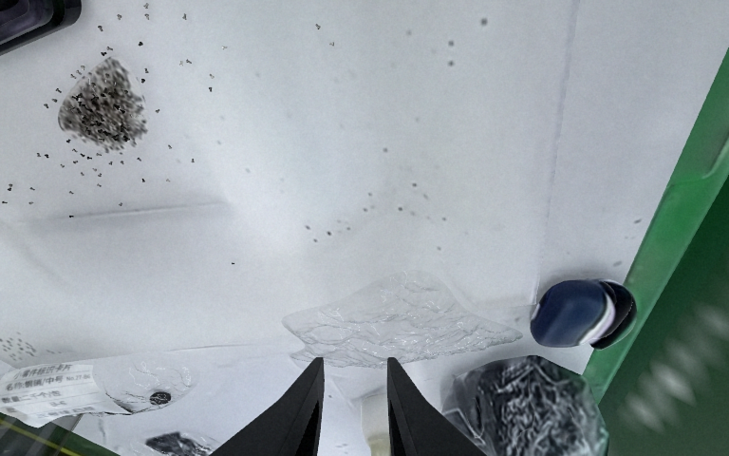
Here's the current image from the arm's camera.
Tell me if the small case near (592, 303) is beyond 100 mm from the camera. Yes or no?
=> Yes
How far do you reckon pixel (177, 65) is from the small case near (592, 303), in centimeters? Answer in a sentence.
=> The distance of pixel (177, 65) from the small case near (592, 303) is about 25.8 cm.
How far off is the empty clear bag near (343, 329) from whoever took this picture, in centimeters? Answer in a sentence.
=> The distance from the camera to the empty clear bag near (343, 329) is 20.1 cm.
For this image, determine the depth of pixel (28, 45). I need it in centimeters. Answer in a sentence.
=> Pixel (28, 45) appears at a camera distance of 11.5 cm.
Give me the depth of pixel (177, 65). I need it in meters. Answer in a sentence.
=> Pixel (177, 65) lies at roughly 0.119 m from the camera.
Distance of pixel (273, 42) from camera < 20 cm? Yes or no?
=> Yes
